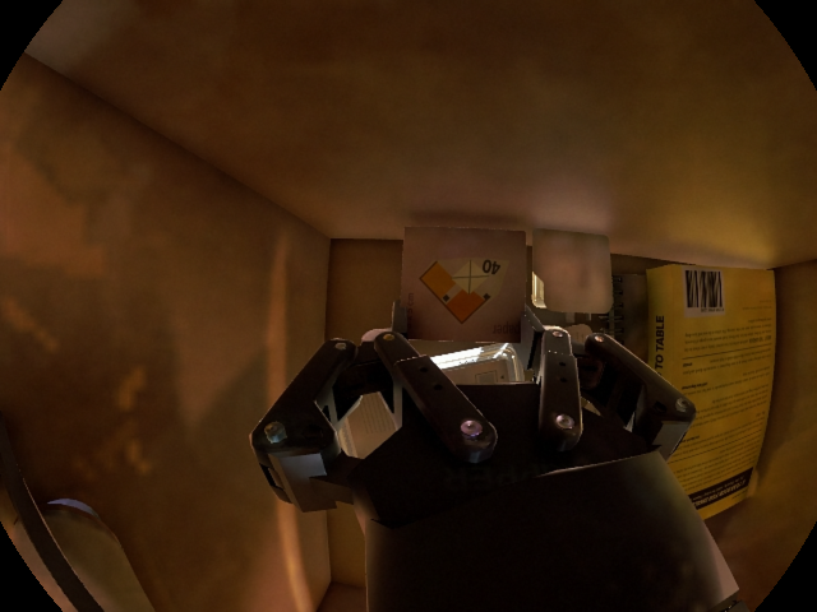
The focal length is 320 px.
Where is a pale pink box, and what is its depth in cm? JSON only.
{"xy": [441, 283], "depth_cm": 15.2}
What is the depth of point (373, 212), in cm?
15.6
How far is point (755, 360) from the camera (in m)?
0.135
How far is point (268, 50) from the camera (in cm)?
4.5
